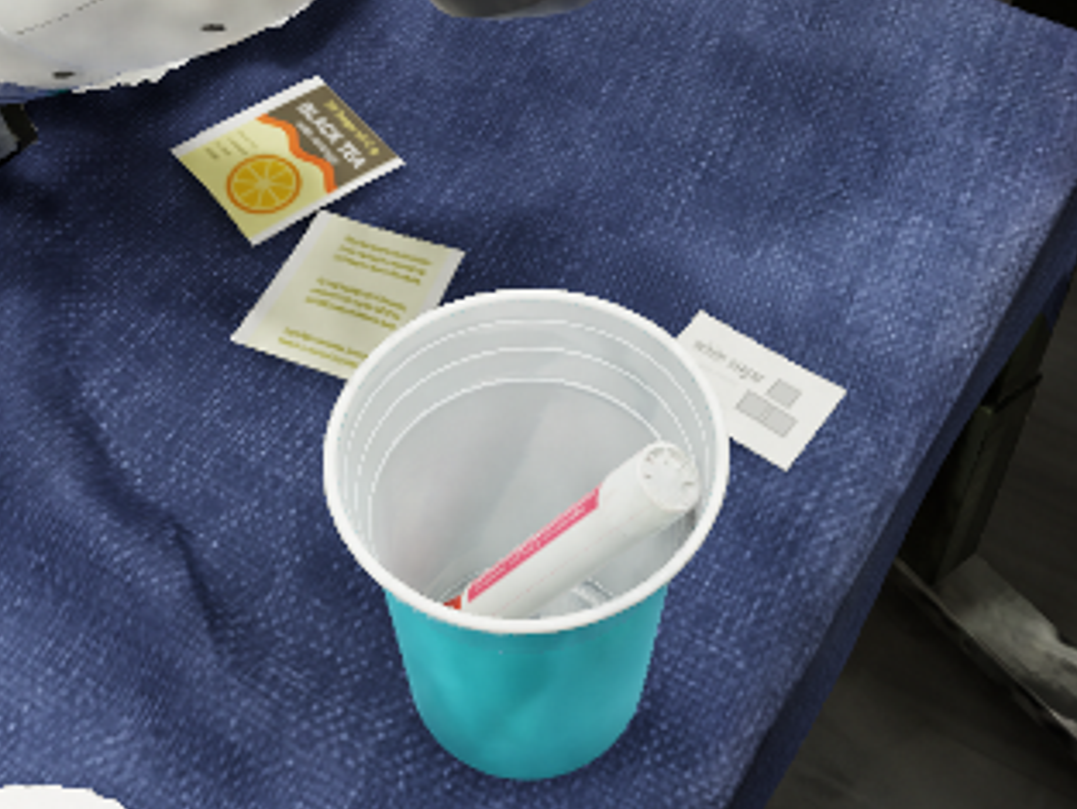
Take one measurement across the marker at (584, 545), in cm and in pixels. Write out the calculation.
Physical size ~ 1.7 cm
Opposite edges: (561, 514), (600, 567)
Size in pixels = sqrt((600 - 561)**2 + (567 - 514)**2) = 66 px
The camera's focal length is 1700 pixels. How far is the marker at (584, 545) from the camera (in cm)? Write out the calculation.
Distance = focal length * physical size / size in pixels = 1700 * 1.7 / 66 = 43.8 cm
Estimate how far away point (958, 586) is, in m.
1.279
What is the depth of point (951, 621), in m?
1.264
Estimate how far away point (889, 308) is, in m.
0.589
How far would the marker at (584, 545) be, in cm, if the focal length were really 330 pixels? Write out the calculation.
Distance = focal length * physical size / size in pixels = 330 * 1.7 / 66 = 8.5 cm
